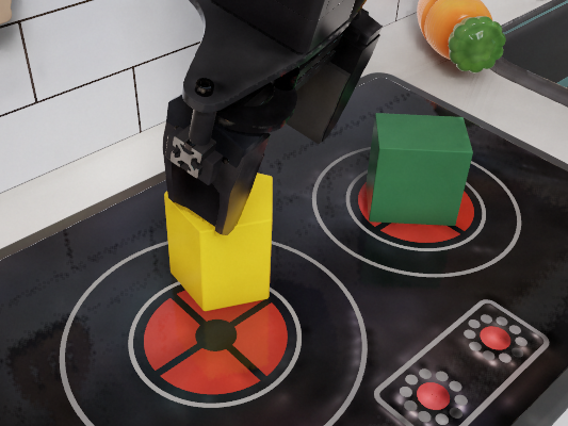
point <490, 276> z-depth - 28.8 centimetres.
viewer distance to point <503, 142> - 36.0 centimetres.
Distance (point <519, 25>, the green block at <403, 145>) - 22.5 centimetres.
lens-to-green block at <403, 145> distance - 28.8 centimetres.
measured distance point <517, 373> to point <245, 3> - 15.3 centimetres.
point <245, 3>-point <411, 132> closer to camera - Point <245, 3>.
